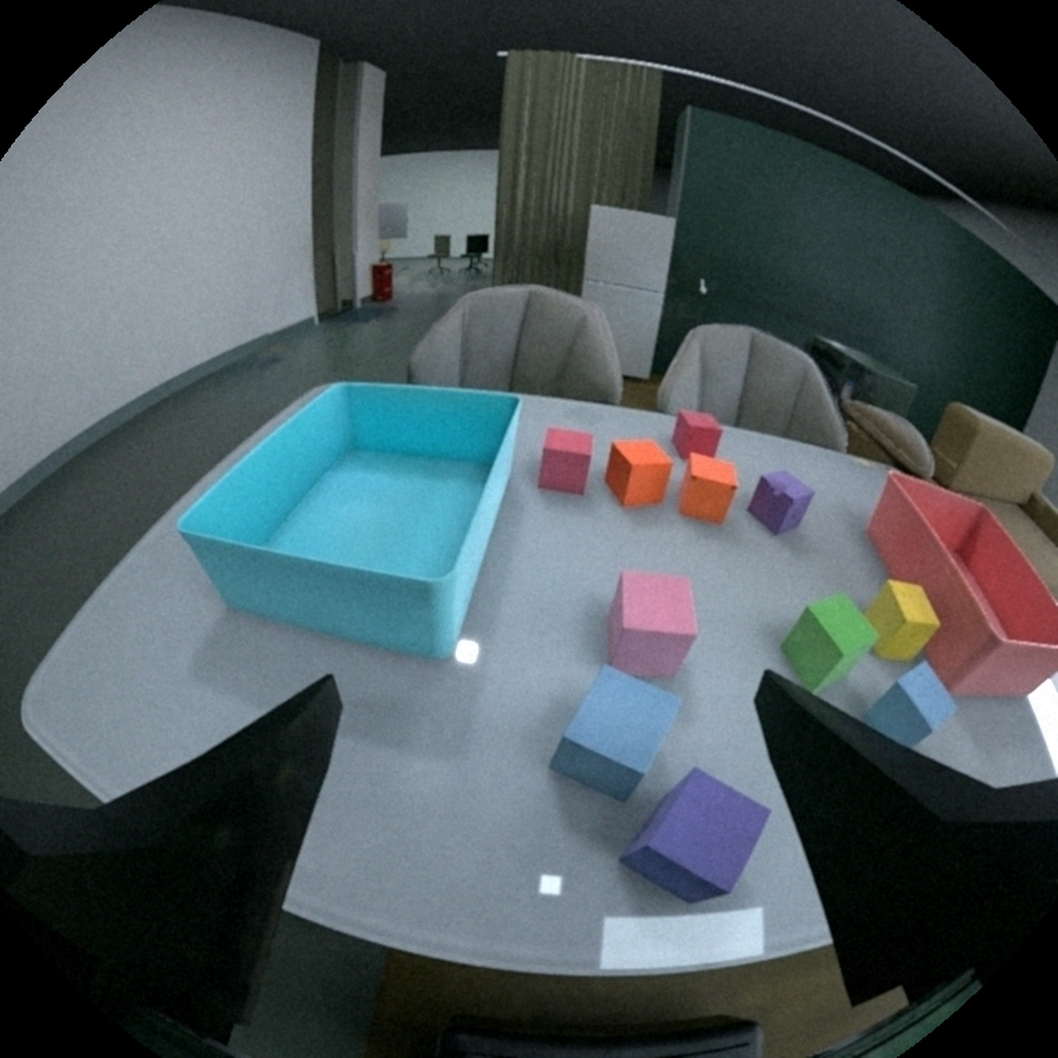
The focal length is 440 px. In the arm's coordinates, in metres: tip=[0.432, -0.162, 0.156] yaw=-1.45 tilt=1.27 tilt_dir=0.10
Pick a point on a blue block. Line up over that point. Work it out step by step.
Blue block: at (631, 740)
Spot straight below the gripper: (512, 858)
Gap right in the image ≈ 0.068 m
Gap up in the image ≈ 0.061 m
Image right, in the arm's axes = (cos(yaw), sin(yaw)) = (cos(-1.45), sin(-1.45)) = (0.121, -0.993)
Image up, in the arm's axes = (-sin(yaw), cos(yaw)) = (0.993, 0.121)
Move = gap right × image right + gap up × image up = 0.068 × (0.121, -0.993) + 0.061 × (0.993, 0.121) = (0.069, -0.060) m
Target = tip + move = (0.432, -0.162) + (0.069, -0.060) = (0.501, -0.222) m
Length of the move = √(0.069² + (-0.060)²) = 0.091 m
Already lined up (within 0.02 m)? 0.091 ≥ 0.02, so no
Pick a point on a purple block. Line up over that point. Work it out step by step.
Purple block: at (681, 849)
Spot straight below the gripper: (512, 858)
Gap right in the image ≈ 0.088 m
Gap up in the image ≈ -0.010 m, after correcting for the viewing angle (in raw pixels, the point is above the landing spot)
Image right, in the arm's axes = (cos(yaw), sin(yaw)) = (cos(-1.45), sin(-1.45)) = (0.121, -0.993)
Image up, in the arm's axes = (-sin(yaw), cos(yaw)) = (0.993, 0.121)
Move = gap right × image right + gap up × image up = 0.088 × (0.121, -0.993) + (-0.010) × (0.993, 0.121) = (0.001, -0.089) m
Target = tip + move = (0.432, -0.162) + (0.001, -0.089) = (0.433, -0.251) m
Length of the move = √(0.001² + (-0.089)²) = 0.089 m
Already lined up (within 0.02 m)? 0.089 ≥ 0.02, so no
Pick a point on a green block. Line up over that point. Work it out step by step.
Green block: at (842, 644)
Spot straight below the gripper: (512, 858)
Gap right in the image ≈ 0.271 m
Gap up in the image ≈ 0.128 m
Image right, in the arm's axes = (cos(yaw), sin(yaw)) = (cos(-1.45), sin(-1.45)) = (0.121, -0.993)
Image up, in the arm's axes = (-sin(yaw), cos(yaw)) = (0.993, 0.121)
Move = gap right × image right + gap up × image up = 0.271 × (0.121, -0.993) + 0.128 × (0.993, 0.121) = (0.160, -0.254) m
Target = tip + move = (0.432, -0.162) + (0.160, -0.254) = (0.592, -0.416) m
Length of the move = √(0.160² + (-0.254)²) = 0.300 m
Already lined up (within 0.02 m)? 0.300 ≥ 0.02, so no
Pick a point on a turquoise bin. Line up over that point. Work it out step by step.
Turquoise bin: at (398, 525)
Spot straight below the gripper: (512, 858)
Gap right in the image ≈ -0.132 m
Gap up in the image ≈ 0.320 m
Image right, in the arm's axes = (cos(yaw), sin(yaw)) = (cos(-1.45), sin(-1.45)) = (0.121, -0.993)
Image up, in the arm's axes = (-sin(yaw), cos(yaw)) = (0.993, 0.121)
Move = gap right × image right + gap up × image up = -0.132 × (0.121, -0.993) + 0.320 × (0.993, 0.121) = (0.302, 0.170) m
Target = tip + move = (0.432, -0.162) + (0.302, 0.170) = (0.734, 0.008) m
Length of the move = √(0.302² + 0.170²) = 0.347 m
Already lined up (within 0.02 m)? 0.347 ≥ 0.02, so no
